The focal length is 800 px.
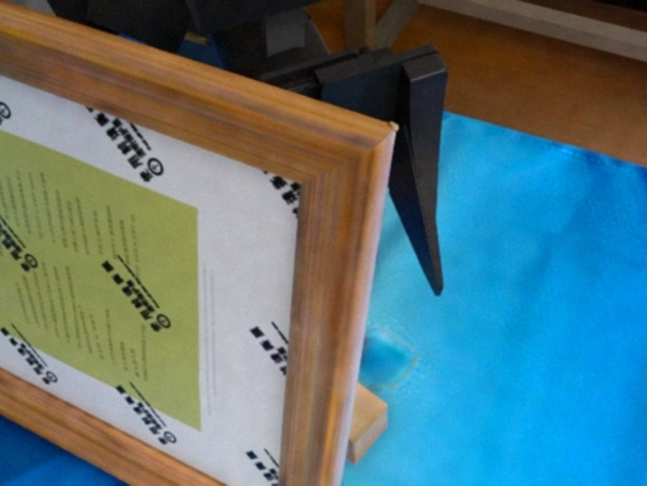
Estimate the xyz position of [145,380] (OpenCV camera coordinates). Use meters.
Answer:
(-0.090, 0.069, 0.405)

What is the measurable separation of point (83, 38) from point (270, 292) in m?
0.120

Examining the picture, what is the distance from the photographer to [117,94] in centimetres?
30.1

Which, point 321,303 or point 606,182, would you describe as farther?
point 606,182

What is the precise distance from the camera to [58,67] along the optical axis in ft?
1.004

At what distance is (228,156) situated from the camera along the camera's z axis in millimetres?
292

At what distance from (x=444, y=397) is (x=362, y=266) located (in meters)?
0.216

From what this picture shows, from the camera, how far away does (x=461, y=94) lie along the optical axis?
68.52 inches

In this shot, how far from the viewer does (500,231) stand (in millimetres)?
555

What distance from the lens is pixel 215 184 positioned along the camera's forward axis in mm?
309

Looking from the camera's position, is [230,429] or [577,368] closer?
[230,429]

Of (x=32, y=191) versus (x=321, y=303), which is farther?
(x=32, y=191)

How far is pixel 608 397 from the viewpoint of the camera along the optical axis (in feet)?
1.551

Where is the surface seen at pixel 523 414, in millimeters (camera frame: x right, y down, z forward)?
(117, 100, 469)

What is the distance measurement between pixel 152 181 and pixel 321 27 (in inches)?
65.35

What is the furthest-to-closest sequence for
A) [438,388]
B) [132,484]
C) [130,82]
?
[438,388]
[132,484]
[130,82]

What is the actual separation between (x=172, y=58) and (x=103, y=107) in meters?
0.039

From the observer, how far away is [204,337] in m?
0.363

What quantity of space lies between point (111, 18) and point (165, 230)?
13.9cm

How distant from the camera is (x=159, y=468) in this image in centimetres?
43.2

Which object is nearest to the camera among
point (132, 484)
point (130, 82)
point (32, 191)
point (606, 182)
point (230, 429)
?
point (130, 82)

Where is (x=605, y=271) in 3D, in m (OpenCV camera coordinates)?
(0.186, 0.019, 0.531)
